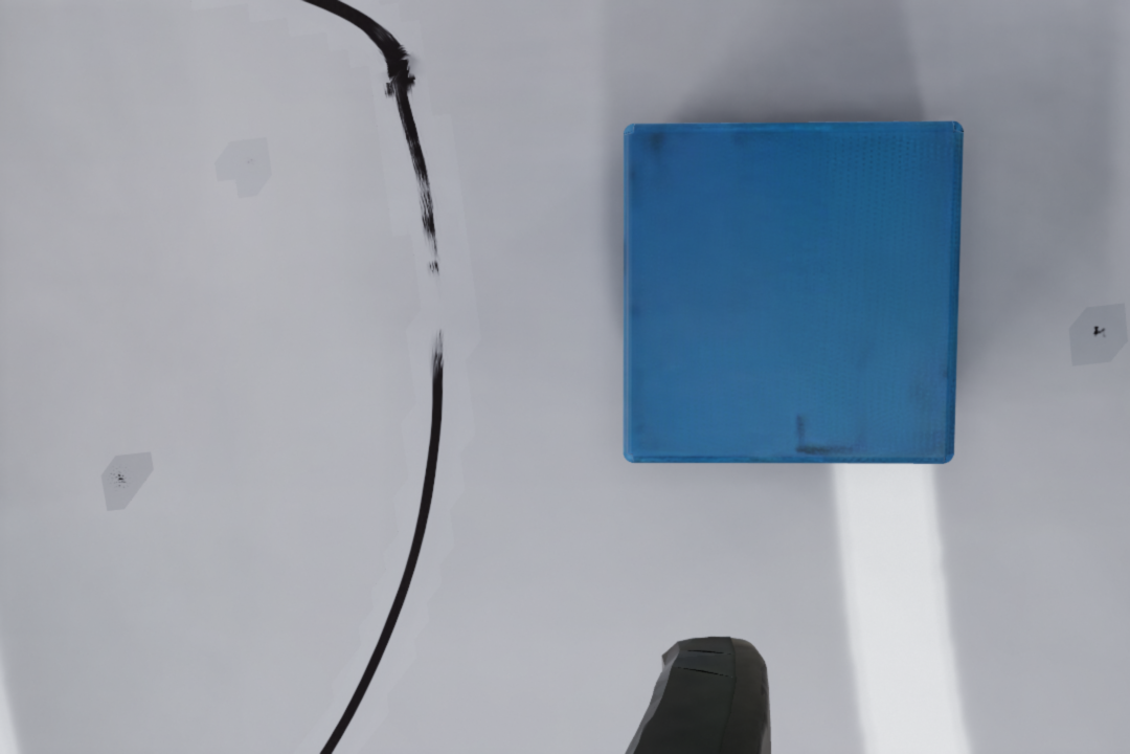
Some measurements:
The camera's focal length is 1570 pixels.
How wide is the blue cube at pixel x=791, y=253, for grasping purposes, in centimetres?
4.9 centimetres, roughly.
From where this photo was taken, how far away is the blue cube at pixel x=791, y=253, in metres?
0.230 metres or so.
